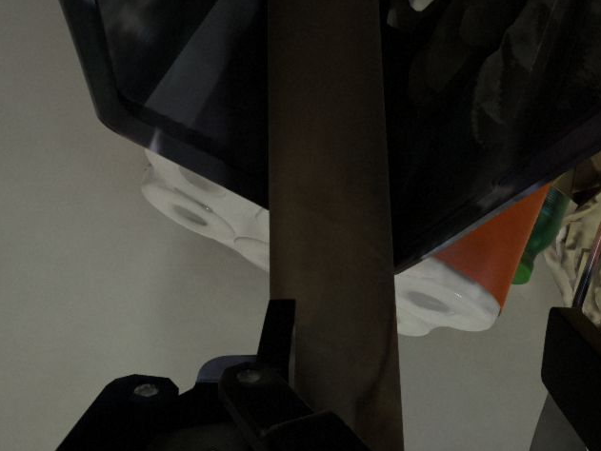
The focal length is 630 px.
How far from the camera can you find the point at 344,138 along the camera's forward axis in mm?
225

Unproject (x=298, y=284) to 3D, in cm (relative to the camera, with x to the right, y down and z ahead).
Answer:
(-0.1, 2.0, 21.5)

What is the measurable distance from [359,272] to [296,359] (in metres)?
0.036

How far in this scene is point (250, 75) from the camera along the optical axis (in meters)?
0.277

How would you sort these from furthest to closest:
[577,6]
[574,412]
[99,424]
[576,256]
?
[576,256] → [577,6] → [574,412] → [99,424]

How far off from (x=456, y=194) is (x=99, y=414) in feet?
0.483

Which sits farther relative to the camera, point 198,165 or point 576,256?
point 576,256

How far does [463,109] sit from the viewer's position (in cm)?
26.7

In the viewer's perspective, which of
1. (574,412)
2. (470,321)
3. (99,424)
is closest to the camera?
(99,424)

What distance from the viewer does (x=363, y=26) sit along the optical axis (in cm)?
24.1

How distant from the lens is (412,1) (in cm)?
22.1

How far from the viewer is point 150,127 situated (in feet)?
0.864

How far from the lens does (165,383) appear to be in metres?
0.114

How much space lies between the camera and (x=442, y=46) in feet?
0.793

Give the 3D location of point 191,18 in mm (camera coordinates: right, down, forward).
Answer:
(-48, -92, 277)

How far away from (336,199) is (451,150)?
6.2cm

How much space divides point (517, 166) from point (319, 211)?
7.6 centimetres

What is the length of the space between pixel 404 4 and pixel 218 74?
87 millimetres

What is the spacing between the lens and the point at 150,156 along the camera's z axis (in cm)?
48.4

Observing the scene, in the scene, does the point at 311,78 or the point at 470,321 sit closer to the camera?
the point at 311,78

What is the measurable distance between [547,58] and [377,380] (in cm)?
11.3

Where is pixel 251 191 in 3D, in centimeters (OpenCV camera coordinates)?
(-2.1, -1.4, 26.4)

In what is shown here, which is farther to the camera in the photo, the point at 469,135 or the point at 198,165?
the point at 198,165
